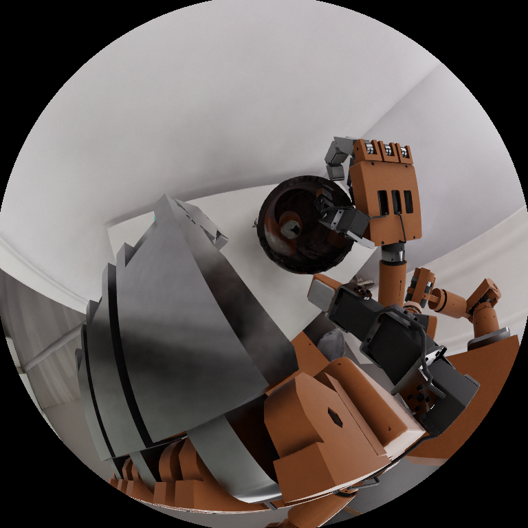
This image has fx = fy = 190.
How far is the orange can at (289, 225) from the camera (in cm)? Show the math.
Actual span ≈ 6.2 cm
Edges: (279, 225), (302, 225)
Span in the image = 302 - 279 = 23 px
Distance = focal length × actual span / span in the image = 190 × 6.2 / 23 = 51.2 cm
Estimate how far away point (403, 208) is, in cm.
21.9
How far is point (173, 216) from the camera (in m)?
0.045
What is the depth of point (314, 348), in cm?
95.5
